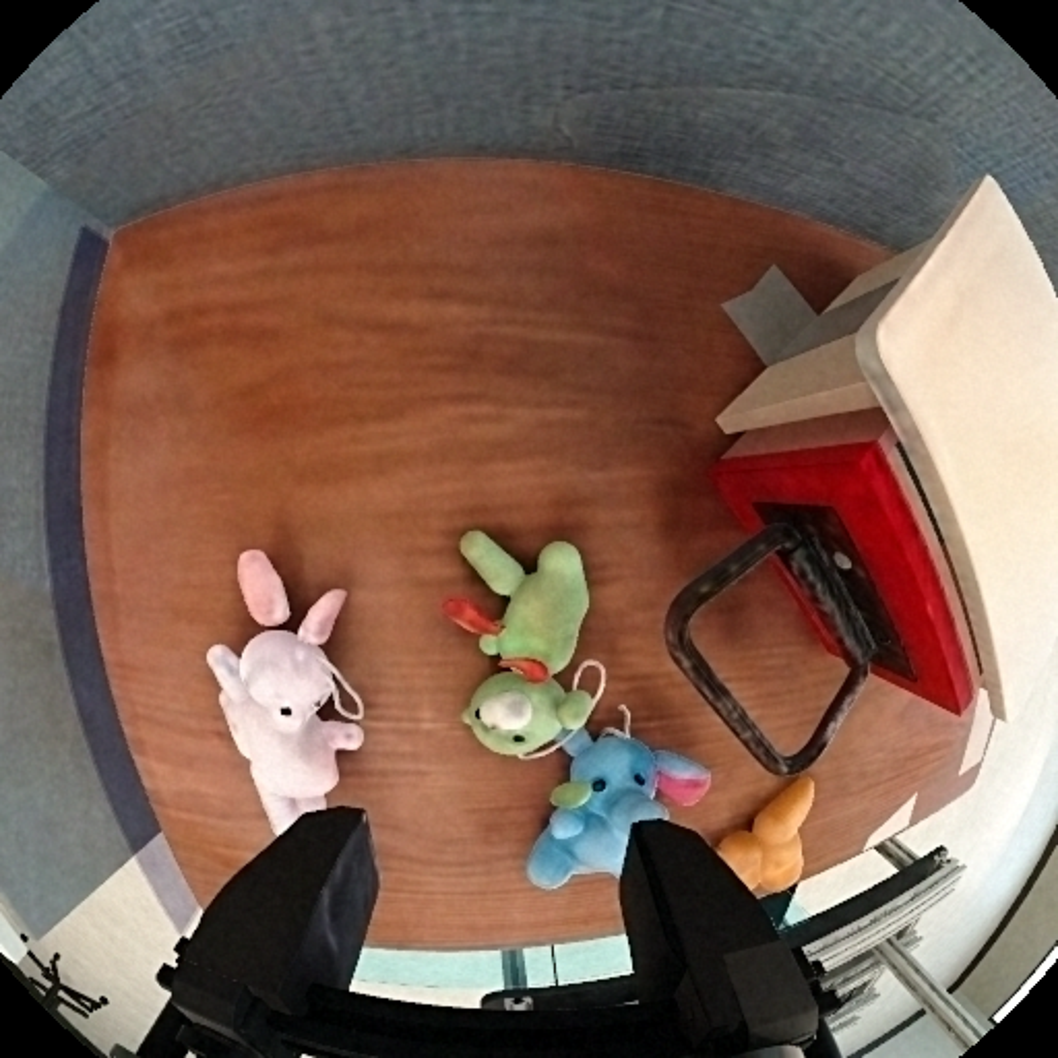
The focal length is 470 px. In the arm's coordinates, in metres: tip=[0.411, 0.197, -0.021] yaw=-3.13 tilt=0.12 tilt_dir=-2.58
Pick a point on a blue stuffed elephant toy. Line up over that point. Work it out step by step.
Blue stuffed elephant toy: at (618, 798)
Where the gripper would land: (489, 720)
Gap right in the image ≈ 0.044 m
Gap up in the image ≈ -0.034 m
Image right, in the arm's axes = (cos(yaw), sin(yaw)) = (cos(-3.13), sin(-3.13)) = (-1.000, -0.012)
Image up, in the arm's axes = (-sin(yaw), cos(yaw)) = (0.012, -1.000)
Move = gap right × image right + gap up × image up = 0.044 × (-1.000, -0.012) + (-0.034) × (0.012, -1.000) = (-0.044, 0.033) m
New position = tip + move = (0.411, 0.197) + (-0.044, 0.033) = (0.367, 0.230) m
Distance to move = √((-0.044)² + 0.033²) = 0.055 m
Lined up to begin with (within 0.02 m)? 0.055 ≥ 0.02, so no
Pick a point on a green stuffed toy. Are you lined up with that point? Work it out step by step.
Green stuffed toy: at (542, 705)
Where the gripper would land: (489, 720)
Gap right in the image ≈ 0.017 m
Gap up in the image ≈ 0.004 m
Image right, in the arm's axes = (cos(yaw), sin(yaw)) = (cos(-3.13), sin(-3.13)) = (-1.000, -0.012)
Image up, in the arm's axes = (-sin(yaw), cos(yaw)) = (0.012, -1.000)
Move = gap right × image right + gap up × image up = 0.017 × (-1.000, -0.012) + 0.004 × (0.012, -1.000) = (-0.017, -0.004) m
New position = tip + move = (0.411, 0.197) + (-0.017, -0.004) = (0.394, 0.193) m
Distance to move = √((-0.017)² + (-0.004)²) = 0.017 m
Lined up (within 0.02 m)? 0.017 < 0.02, so yes
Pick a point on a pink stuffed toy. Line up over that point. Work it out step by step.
Pink stuffed toy: at (259, 713)
Where the gripper would land: (489, 720)
Gap right in the image ≈ -0.083 m
Gap up in the image ≈ -0.005 m
Image right, in the arm's axes = (cos(yaw), sin(yaw)) = (cos(-3.13), sin(-3.13)) = (-1.000, -0.012)
Image up, in the arm's axes = (-sin(yaw), cos(yaw)) = (0.012, -1.000)
Move = gap right × image right + gap up × image up = -0.083 × (-1.000, -0.012) + (-0.005) × (0.012, -1.000) = (0.083, 0.006) m
New position = tip + move = (0.411, 0.197) + (0.083, 0.006) = (0.494, 0.203) m
Distance to move = √(0.083² + 0.006²) = 0.083 m
Lined up to begin with (within 0.02 m)? 0.083 ≥ 0.02, so no
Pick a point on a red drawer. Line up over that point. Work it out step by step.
Red drawer: at (858, 583)
Where the gripper would land: (489, 720)
Gap right in the image ≈ 0.116 m
Gap up in the image ≈ 0.045 m
Image right, in the arm's axes = (cos(yaw), sin(yaw)) = (cos(-3.13), sin(-3.13)) = (-1.000, -0.012)
Image up, in the arm's axes = (-sin(yaw), cos(yaw)) = (0.012, -1.000)
Move = gap right × image right + gap up × image up = 0.116 × (-1.000, -0.012) + 0.045 × (0.012, -1.000) = (-0.115, -0.046) m
New position = tip + move = (0.411, 0.197) + (-0.115, -0.046) = (0.296, 0.151) m
Distance to move = √((-0.115)² + (-0.046)²) = 0.124 m
Lined up to begin with (within 0.02 m)? 0.124 ≥ 0.02, so no
